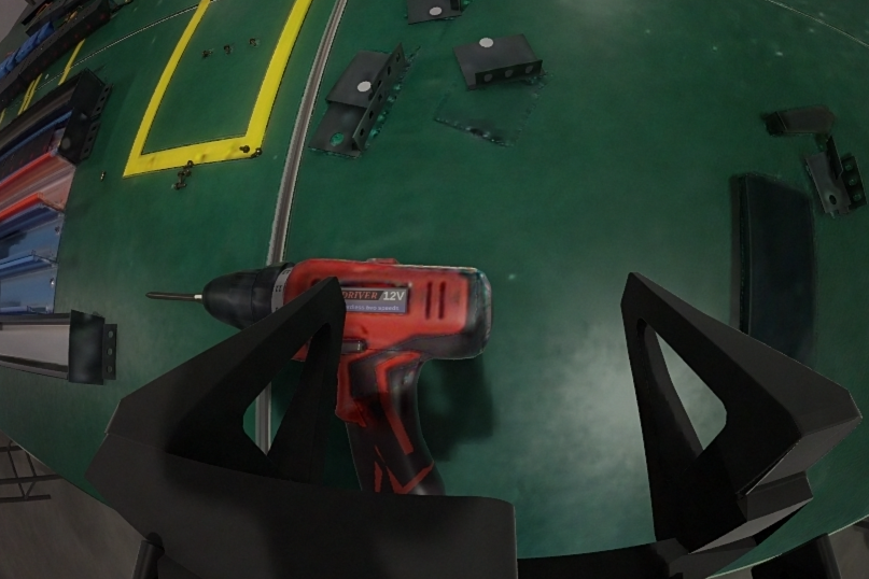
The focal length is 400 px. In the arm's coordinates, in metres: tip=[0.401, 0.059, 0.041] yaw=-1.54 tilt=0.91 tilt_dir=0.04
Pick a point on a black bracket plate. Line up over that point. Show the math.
Black bracket plate: at (502, 62)
Spot straight below the gripper: (485, 319)
Error right in the image ≈ 0.017 m
Error up in the image ≈ 0.210 m
Image right, in the arm's axes = (cos(yaw), sin(yaw)) = (cos(-1.54), sin(-1.54)) = (0.031, -1.000)
Image up, in the arm's axes = (-sin(yaw), cos(yaw)) = (1.000, 0.031)
Move = error right × image right + error up × image up = 0.017 × (0.031, -1.000) + 0.210 × (1.000, 0.031) = (0.211, -0.010) m
Goal = tip + move = (0.401, 0.059) + (0.211, -0.010) = (0.612, 0.049) m
Length of the move = √(0.211² + (-0.010)²) = 0.211 m
Lined up before moving (within 0.02 m)? 0.211 ≥ 0.02, so no
